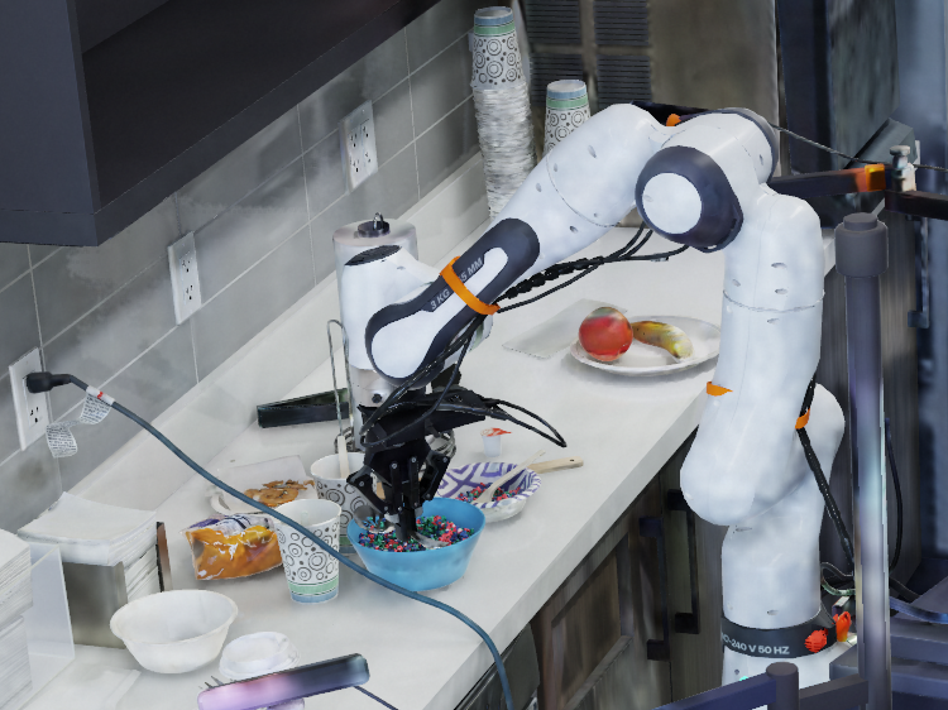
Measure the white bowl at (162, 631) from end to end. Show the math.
Actual size ≈ 13.8 cm
Opposite edges: (112, 631), (227, 631)
Size in pixels = 227 - 112 = 115 px
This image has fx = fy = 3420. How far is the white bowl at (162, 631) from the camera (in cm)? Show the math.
Depth = focal length * actual size / size in pixels = 3420 * 13.8 / 115 = 410.4 cm
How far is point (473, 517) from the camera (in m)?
4.336
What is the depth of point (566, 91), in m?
5.319
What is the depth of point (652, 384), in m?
4.846
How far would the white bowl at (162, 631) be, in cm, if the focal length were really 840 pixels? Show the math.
Depth = focal length * actual size / size in pixels = 840 * 13.8 / 115 = 100.8 cm
